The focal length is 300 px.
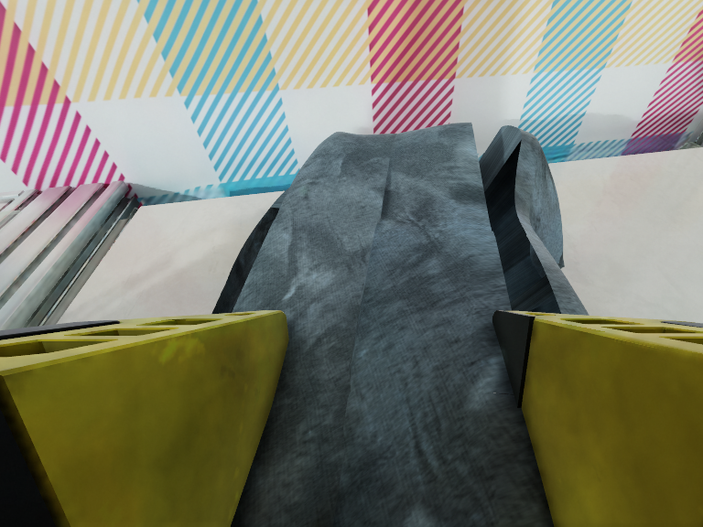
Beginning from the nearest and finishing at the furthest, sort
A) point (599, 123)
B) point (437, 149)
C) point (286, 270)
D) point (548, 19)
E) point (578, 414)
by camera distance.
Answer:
point (578, 414)
point (286, 270)
point (437, 149)
point (548, 19)
point (599, 123)

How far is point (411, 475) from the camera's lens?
0.06 metres

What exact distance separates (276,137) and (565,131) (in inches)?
13.62

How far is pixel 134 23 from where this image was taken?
266 mm

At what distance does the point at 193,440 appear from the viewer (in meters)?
0.05

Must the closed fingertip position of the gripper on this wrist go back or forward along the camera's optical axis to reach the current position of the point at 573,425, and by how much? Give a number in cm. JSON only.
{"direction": "back", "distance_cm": 4.1}

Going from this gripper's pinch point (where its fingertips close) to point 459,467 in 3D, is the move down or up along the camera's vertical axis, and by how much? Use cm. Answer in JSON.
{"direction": "down", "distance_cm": 2.3}

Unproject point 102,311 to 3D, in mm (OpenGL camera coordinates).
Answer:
(-154, -31, -222)

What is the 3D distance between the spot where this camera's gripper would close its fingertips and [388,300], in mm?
11

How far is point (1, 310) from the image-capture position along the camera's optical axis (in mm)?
235

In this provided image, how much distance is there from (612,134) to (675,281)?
28.4 cm

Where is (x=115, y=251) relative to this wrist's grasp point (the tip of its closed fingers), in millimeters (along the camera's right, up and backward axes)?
(-189, 29, -182)

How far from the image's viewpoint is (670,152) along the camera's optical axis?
29.2 centimetres

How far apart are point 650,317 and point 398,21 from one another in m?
0.30

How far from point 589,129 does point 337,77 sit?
0.32 m

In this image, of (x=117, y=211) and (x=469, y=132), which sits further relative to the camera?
(x=117, y=211)

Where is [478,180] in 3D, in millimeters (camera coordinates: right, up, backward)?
(58, 37, -128)

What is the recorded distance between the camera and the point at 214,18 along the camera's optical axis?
264 millimetres

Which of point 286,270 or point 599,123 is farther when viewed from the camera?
point 599,123

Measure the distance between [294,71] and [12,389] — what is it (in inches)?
12.69

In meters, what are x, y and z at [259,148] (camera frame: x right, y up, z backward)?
(-0.090, 0.121, -0.340)

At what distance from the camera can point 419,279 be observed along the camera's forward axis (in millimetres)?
94

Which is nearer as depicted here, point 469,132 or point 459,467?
point 459,467

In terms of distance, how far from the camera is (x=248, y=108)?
0.31 meters

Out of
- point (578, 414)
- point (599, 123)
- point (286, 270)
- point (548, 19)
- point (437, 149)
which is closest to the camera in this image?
point (578, 414)

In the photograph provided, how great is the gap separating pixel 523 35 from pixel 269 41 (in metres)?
0.24

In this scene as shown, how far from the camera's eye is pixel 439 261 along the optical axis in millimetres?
98
